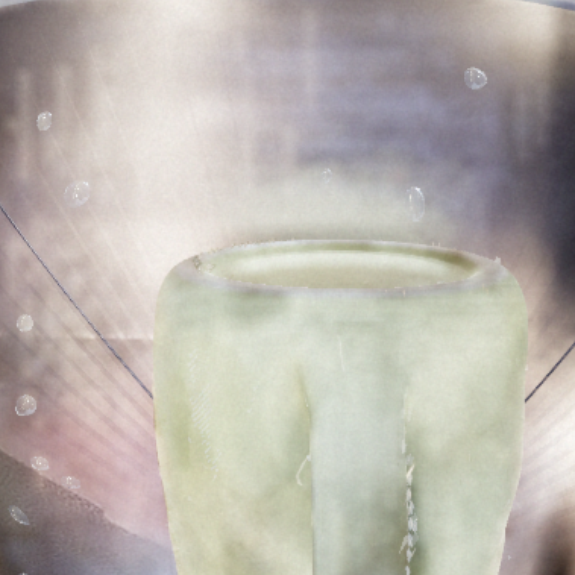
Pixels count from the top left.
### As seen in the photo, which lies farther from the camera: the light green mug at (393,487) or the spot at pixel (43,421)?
the spot at pixel (43,421)

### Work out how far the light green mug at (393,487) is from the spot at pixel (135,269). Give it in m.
around 0.118 m

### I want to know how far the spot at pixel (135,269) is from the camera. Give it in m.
around 0.166 m

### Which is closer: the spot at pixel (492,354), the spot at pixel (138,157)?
the spot at pixel (492,354)

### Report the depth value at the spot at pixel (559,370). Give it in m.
around 0.173 m

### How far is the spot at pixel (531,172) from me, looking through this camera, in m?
around 0.158 m

